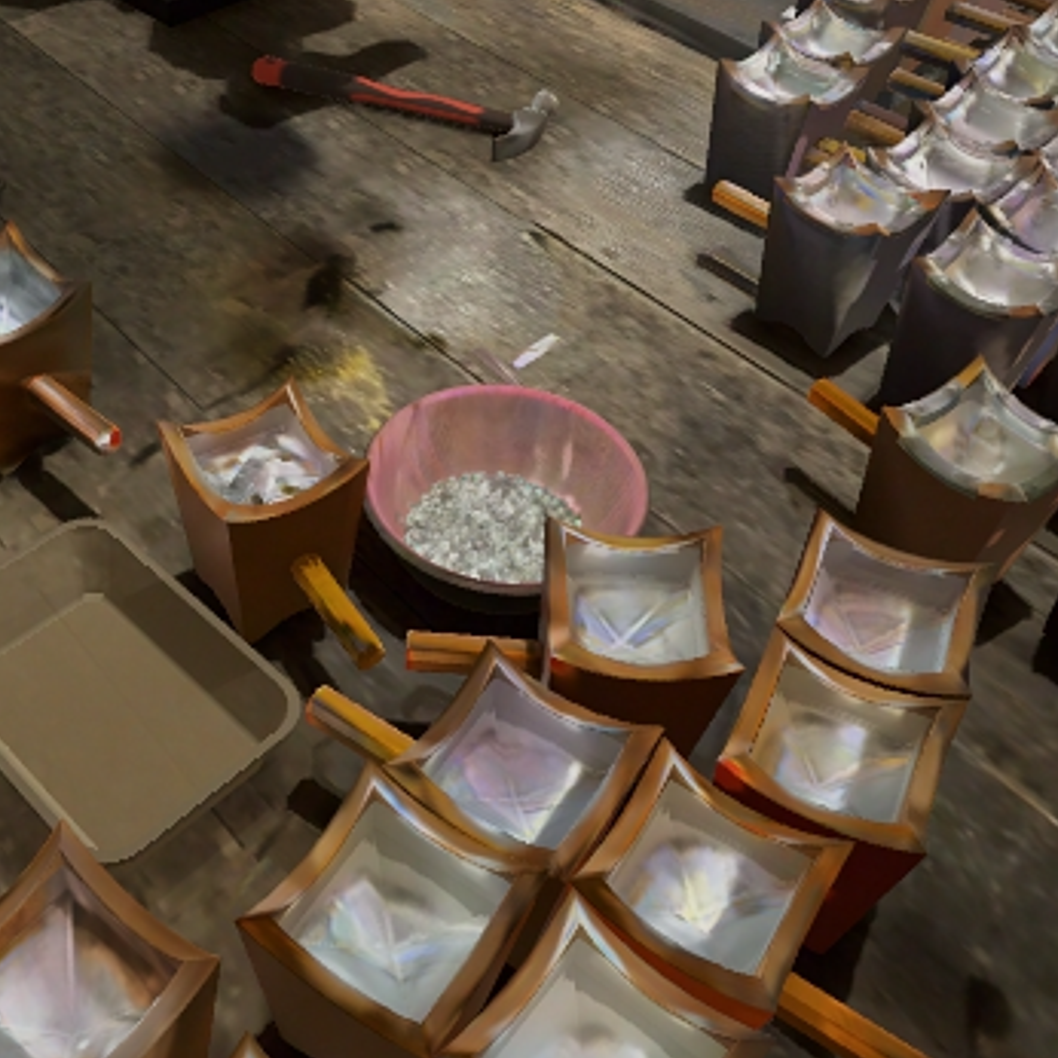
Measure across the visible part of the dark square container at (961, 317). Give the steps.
True span ≈ 10.3 cm
Opposite edges: (902, 294), (1039, 347)
Span in pixels = √((1039 − 902)² + (347 − 294)²) = 147 px
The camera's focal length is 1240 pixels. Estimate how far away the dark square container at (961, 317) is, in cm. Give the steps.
Distance = focal length × true span ÷ span in pixels = 1240 × 10.3 ÷ 147 = 86.9 cm
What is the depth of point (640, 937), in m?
0.496
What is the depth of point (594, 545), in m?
0.638
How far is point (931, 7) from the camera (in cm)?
112.9
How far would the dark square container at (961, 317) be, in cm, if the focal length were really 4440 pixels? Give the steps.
Distance = focal length × true span ÷ span in pixels = 4440 × 10.3 ÷ 147 = 311.1 cm
